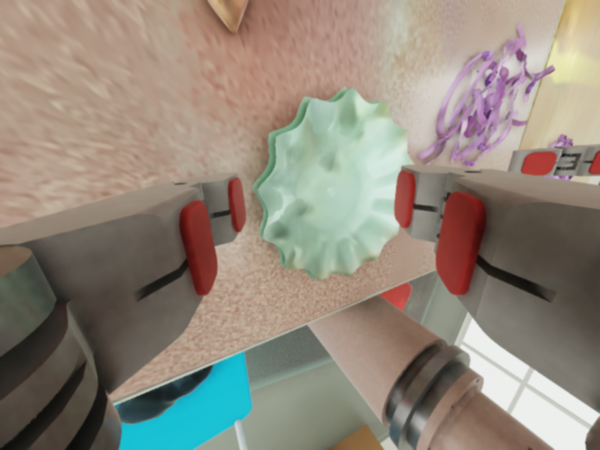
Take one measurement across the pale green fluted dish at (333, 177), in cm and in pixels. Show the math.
Actual size ≈ 17.5 cm
Edge pixels: (307, 270), (365, 101)
Size in the image = √((365 − 307)² + (270 − 101)²) = 179 px
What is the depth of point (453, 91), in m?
0.31
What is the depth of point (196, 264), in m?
0.06
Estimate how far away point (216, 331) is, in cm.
23.3
